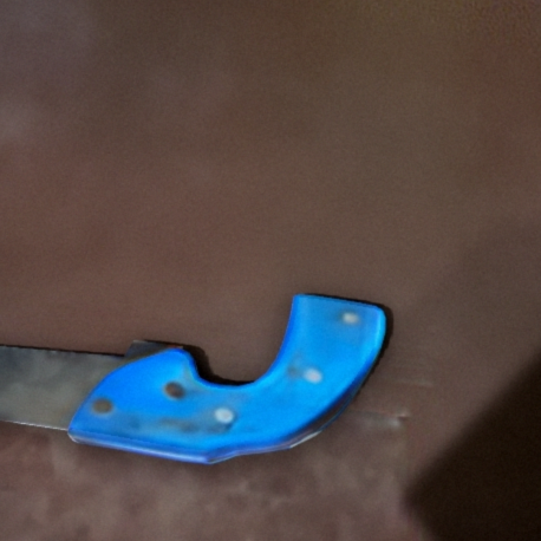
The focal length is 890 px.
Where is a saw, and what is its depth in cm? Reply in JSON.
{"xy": [152, 410], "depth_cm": 41.0}
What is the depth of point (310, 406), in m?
0.418
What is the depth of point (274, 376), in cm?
42.2
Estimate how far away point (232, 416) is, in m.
0.412
